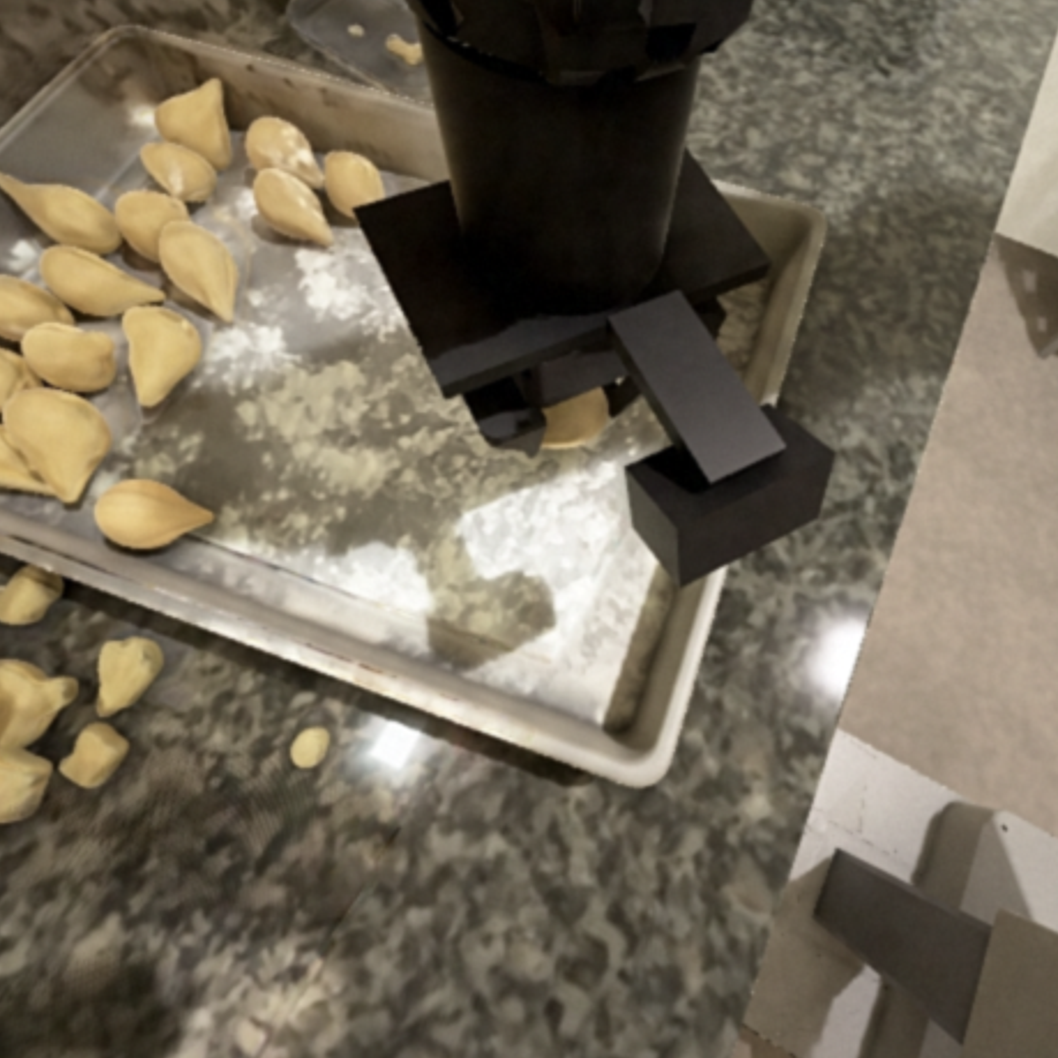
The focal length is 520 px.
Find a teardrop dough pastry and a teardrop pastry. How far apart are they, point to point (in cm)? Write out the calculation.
Teardrop dough pastry: pixel (132, 508), depth ≈ 21.4 cm
Teardrop pastry: pixel (109, 296), depth ≈ 26.1 cm
Gap in the image plane ≈ 12.4 cm
Depth gap = 26.1 − 21.4 = 4.7 cm
Distance = √(gap in the image plane² + depth gap²) = √(12.4² + 4.7²) = 13.3 cm
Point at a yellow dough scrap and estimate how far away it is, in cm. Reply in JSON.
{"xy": [26, 602], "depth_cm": 21.8}
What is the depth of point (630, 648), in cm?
23.6
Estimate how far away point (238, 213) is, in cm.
29.8
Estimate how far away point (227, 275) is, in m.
0.267
